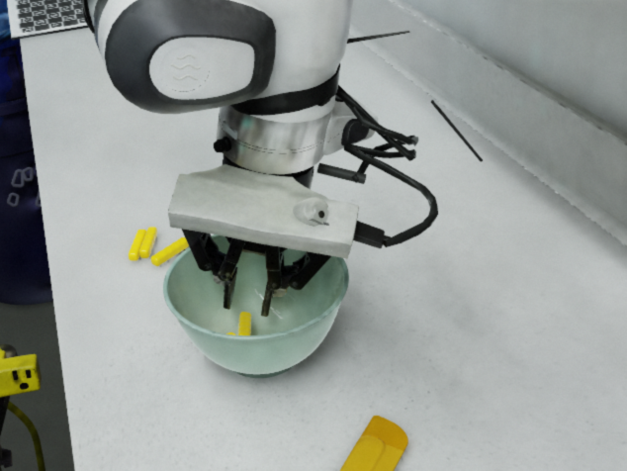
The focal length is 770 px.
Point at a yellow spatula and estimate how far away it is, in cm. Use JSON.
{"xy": [378, 456], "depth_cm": 61.0}
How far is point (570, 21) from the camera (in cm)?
87.8
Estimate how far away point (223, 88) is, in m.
0.500
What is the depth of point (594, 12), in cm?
83.6
